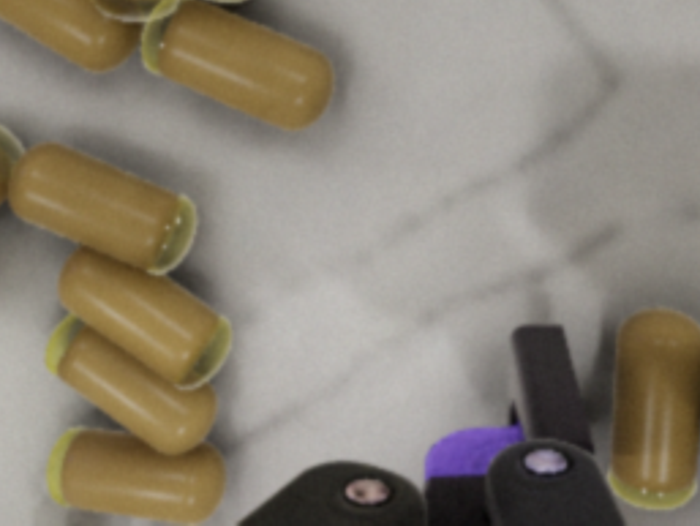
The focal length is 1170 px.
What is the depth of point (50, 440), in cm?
18.7
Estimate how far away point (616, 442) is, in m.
0.16
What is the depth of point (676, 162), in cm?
16.3
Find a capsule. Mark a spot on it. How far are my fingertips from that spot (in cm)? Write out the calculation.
Where the fingertips would meet: pixel (642, 396), depth ≈ 16.6 cm
Capsule: pixel (118, 211), depth ≈ 16.6 cm
Ahead = object depth - fingertip depth = 16.6 - 16.6 = 0.0 cm
Right of the fingertips ≈ -7.4 cm
Down from the fingertips ≈ -2.6 cm
Total distance = √(ahead² + right² + down²) = √(0.0² + (-7.4)² + (-2.6)²) = 7.8 cm
